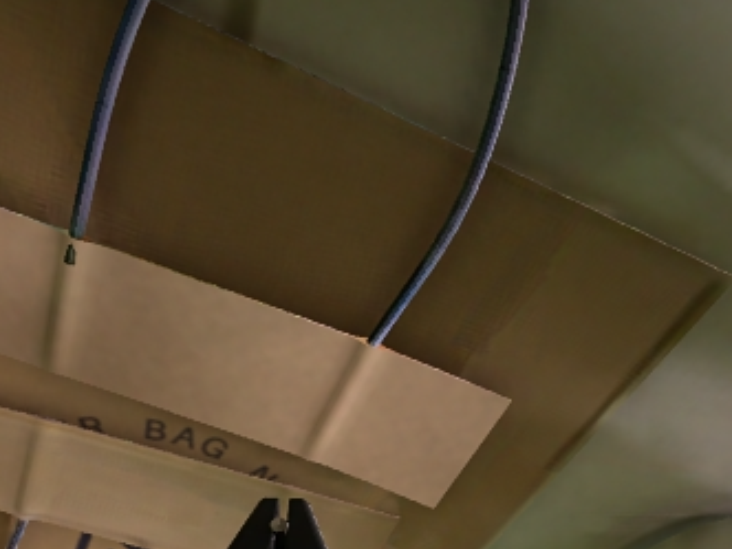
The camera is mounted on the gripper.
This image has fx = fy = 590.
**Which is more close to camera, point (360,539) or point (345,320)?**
Pretty sure it's point (345,320).

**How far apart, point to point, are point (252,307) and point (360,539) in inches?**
My estimate is 3.8 inches.

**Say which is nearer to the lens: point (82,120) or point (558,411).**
Going with point (82,120).

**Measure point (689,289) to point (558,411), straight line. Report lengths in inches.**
Roughly 1.9 inches.

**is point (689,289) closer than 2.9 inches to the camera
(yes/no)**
no

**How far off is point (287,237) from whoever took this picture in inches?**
Around 5.8 inches.

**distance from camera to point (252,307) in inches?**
Looks like 5.9 inches.

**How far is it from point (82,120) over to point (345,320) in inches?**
My estimate is 3.0 inches.

